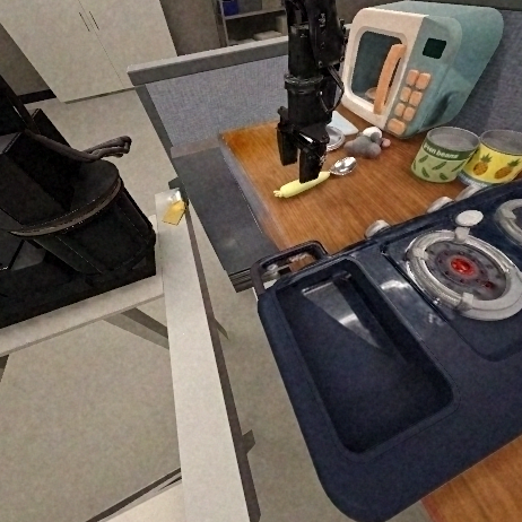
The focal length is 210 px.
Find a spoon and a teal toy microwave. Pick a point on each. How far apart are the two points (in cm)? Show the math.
Spoon: pixel (294, 185), depth ≈ 31.3 cm
Teal toy microwave: pixel (423, 45), depth ≈ 30.1 cm
Difference in the image plane ≈ 26.6 cm
Depth difference = 31.3 - 30.1 = 1.2 cm
Straight-line distance = √(difference in the image plane² + depth difference²) = √(26.6² + 1.2²) = 26.6 cm
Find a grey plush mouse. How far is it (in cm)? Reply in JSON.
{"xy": [372, 135], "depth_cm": 35.3}
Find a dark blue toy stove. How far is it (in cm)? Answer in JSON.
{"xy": [385, 419], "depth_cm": 15.1}
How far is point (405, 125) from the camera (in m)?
0.367
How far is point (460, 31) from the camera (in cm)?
26.7
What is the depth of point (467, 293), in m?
0.163
